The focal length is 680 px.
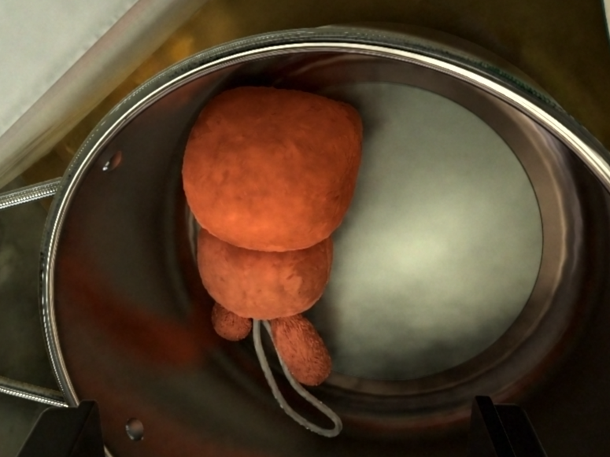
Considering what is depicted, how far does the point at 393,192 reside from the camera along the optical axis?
0.579 feet

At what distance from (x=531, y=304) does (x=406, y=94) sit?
0.065m

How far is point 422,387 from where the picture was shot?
197mm

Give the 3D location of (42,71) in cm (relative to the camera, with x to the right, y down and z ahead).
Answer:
(-3.2, -1.9, 8.3)

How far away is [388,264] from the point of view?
0.184m

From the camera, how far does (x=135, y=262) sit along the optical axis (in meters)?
0.174

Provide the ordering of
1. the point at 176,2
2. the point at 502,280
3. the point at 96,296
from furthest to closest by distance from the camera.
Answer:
the point at 502,280, the point at 96,296, the point at 176,2

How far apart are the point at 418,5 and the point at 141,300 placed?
0.334ft

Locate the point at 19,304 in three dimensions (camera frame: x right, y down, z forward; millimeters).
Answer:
(-75, 20, 176)

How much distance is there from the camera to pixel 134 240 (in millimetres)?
172

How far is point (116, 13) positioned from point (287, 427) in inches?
5.69

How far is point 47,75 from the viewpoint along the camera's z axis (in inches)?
3.28

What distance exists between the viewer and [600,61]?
156mm

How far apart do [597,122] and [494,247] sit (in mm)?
39

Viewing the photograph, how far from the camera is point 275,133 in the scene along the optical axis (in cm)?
14.4

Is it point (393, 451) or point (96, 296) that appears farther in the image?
point (393, 451)

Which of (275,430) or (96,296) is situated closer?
(96,296)
